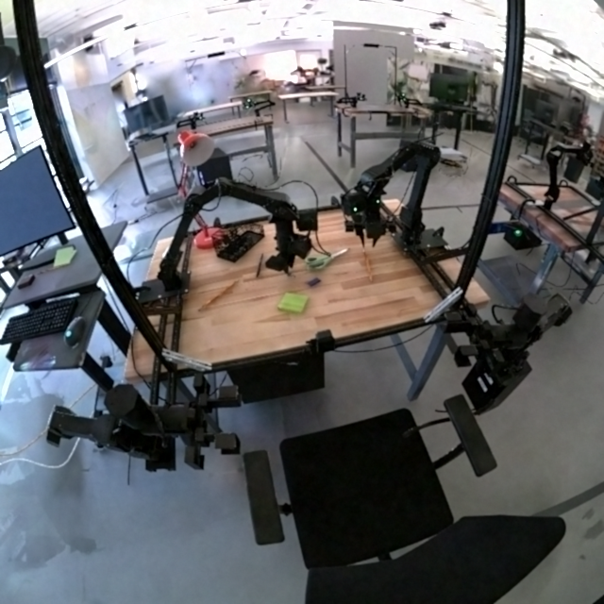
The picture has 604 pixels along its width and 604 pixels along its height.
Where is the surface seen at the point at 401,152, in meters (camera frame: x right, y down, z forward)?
(0.309, -0.464, 0.803)

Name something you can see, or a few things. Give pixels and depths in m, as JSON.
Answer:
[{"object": "mouse", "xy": [79, 326], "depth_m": 0.777}, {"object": "red desk lamp", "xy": [195, 153], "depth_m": 0.939}, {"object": "keyboard", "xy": [18, 325], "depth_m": 0.799}, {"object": "black mesh organizer", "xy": [229, 242], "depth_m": 1.111}]

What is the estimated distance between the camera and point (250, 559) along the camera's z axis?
0.966m

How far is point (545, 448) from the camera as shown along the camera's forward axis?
1133 millimetres

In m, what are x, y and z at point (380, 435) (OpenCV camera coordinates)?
(0.260, 0.440, 0.884)

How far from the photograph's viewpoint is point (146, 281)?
1036 mm

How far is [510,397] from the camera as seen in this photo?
4.605ft

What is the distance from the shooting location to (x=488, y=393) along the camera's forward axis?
781mm

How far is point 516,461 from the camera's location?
1.130 m

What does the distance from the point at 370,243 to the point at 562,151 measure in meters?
1.320

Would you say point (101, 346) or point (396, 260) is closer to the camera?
point (396, 260)

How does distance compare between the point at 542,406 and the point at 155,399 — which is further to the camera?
the point at 542,406

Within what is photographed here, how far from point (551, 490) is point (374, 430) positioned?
1.258 metres

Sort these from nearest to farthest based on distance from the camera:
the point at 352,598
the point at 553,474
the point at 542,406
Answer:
1. the point at 352,598
2. the point at 553,474
3. the point at 542,406

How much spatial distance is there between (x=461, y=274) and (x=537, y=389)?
4.486 feet

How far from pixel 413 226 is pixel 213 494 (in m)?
1.496

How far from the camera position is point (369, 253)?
1093mm

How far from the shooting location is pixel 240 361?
0.796 m
